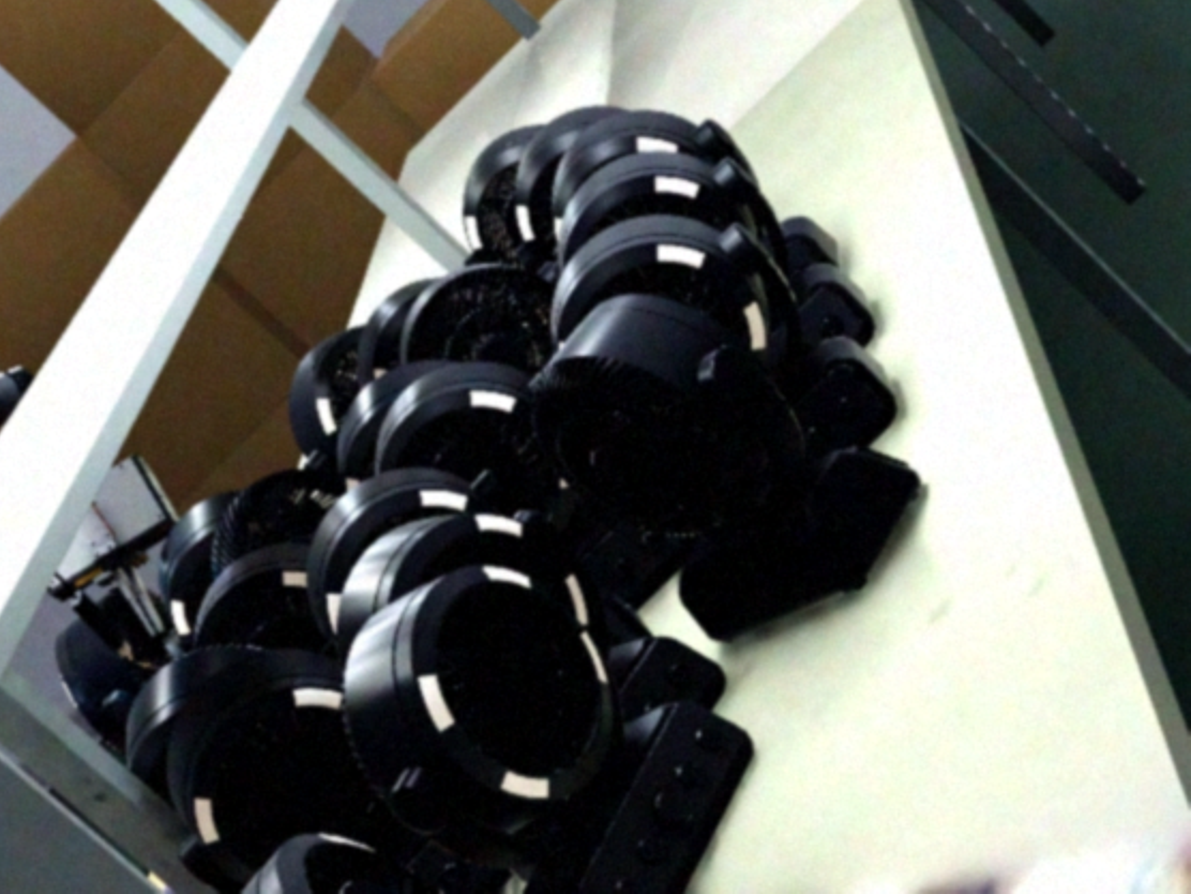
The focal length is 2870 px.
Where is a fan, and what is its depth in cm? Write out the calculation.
Location: (581, 416)
Edge pixels: (552, 359), (860, 589)
Span in pixels = sqrt((860 - 552)**2 + (589 - 359)**2) = 384 px
Actual span ~ 28.2 cm
Distance = focal length * actual span / span in pixels = 2870 * 28.2 / 384 = 210.8 cm
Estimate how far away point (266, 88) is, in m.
3.239
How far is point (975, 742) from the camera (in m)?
1.765
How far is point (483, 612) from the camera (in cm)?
197.5
